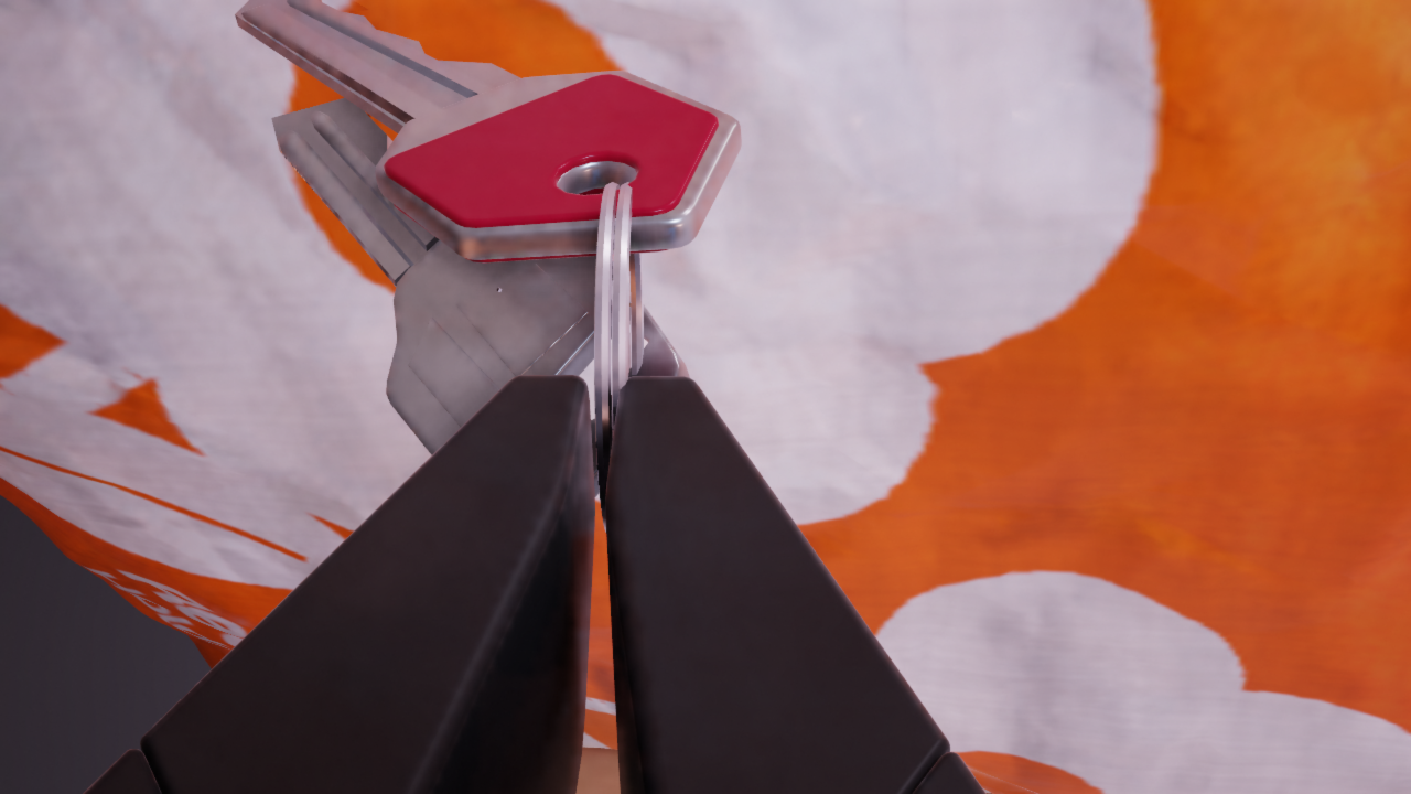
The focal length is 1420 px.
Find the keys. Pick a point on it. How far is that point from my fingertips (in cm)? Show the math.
Where the fingertips would meet: pixel (600, 453), depth ≈ 8.3 cm
Keys: pixel (536, 217), depth ≈ 8.2 cm
Ahead = object depth − fingertip depth = 8.2 − 8.3 = -0.1 cm
Right of the fingertips ≈ -0.4 cm
Down from the fingertips ≈ -1.4 cm
Straight-line distance = √(ahead² + right² + down²) = √((-0.1)² + (-0.4)² + (-1.4)²) = 1.5 cm
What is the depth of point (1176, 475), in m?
0.209
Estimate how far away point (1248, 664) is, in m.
0.243
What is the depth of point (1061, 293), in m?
0.185
